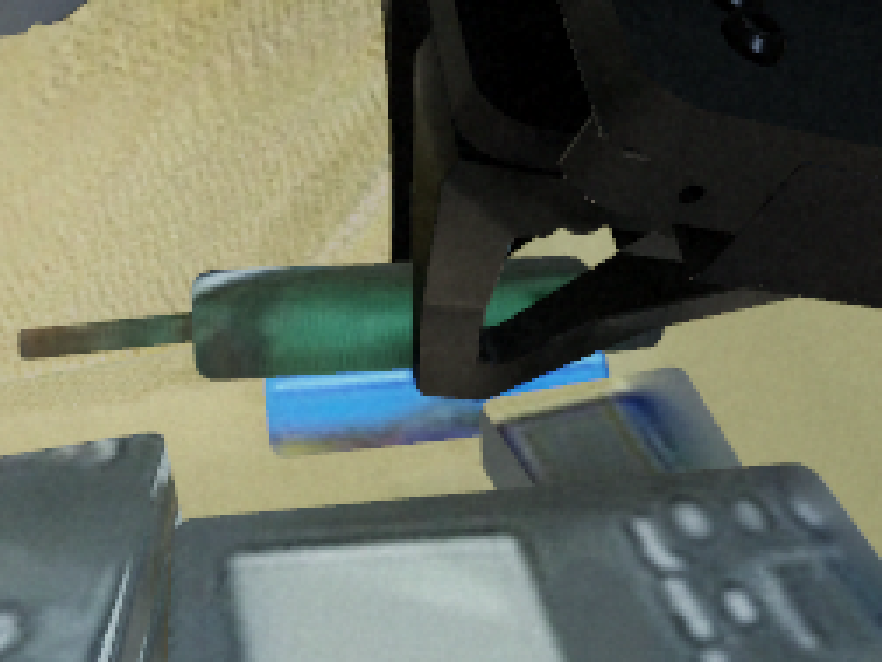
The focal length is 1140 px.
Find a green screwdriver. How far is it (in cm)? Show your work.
Position in the image: (295, 331)
Endpoints: (212, 269), (219, 381)
Span in pixels = √((219 - 212)² + (381 - 269)²) = 112 px
Physical span ≈ 1.8 cm
Depth = focal length × physical span / span in pixels = 1140 × 1.8 / 112 = 18.3 cm
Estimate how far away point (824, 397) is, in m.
0.22
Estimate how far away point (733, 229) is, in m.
0.10
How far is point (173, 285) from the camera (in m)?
0.24
